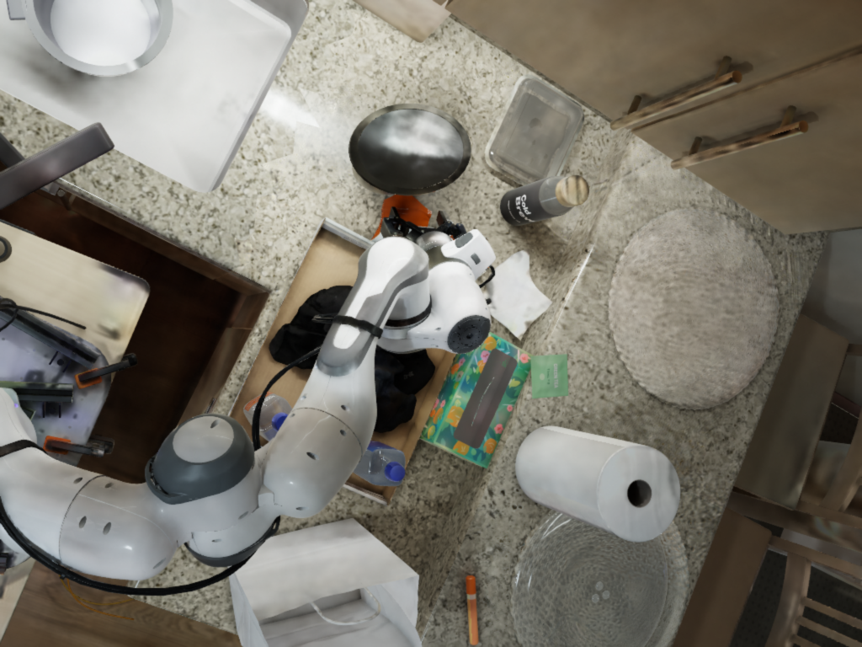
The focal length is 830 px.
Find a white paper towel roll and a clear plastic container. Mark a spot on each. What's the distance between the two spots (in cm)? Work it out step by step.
White paper towel roll: at (638, 505), depth ≈ 124.3 cm
Clear plastic container: at (537, 112), depth ≈ 155.9 cm
Gap across the image ≈ 68.0 cm
Depth gap = 155.9 - 124.3 = 31.6 cm
Total distance = √(gap across the image² + depth gap²) = √(68.0² + 31.6²) = 75.0 cm
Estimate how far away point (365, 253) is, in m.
1.18
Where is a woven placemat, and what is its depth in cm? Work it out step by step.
Pixel: (668, 272)
Edge pixels: (683, 207), (703, 408)
Size in pixels = √((703 - 683)² + (408 - 207)²) = 202 px
Real size ≈ 39.1 cm
Depth = focal length × real size / size in pixels = 830 × 39.1 / 202 = 160.7 cm
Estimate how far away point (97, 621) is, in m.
2.14
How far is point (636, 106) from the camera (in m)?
0.92
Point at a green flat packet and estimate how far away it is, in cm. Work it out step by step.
Pixel: (551, 369)
Edge pixels: (548, 355), (550, 396)
Size in pixels = √((550 - 548)² + (396 - 355)²) = 41 px
Real size ≈ 7.5 cm
Depth = focal length × real size / size in pixels = 830 × 7.5 / 41 = 151.8 cm
